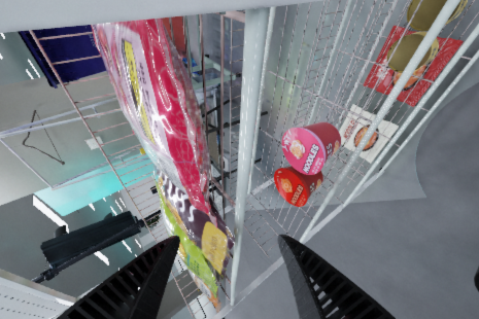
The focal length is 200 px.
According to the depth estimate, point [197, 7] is 6.5 centimetres from the camera.
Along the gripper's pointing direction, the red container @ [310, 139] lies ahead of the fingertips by 20.5 centimetres.
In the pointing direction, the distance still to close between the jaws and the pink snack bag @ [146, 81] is 5.8 centimetres.
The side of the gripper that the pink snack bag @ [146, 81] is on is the left.
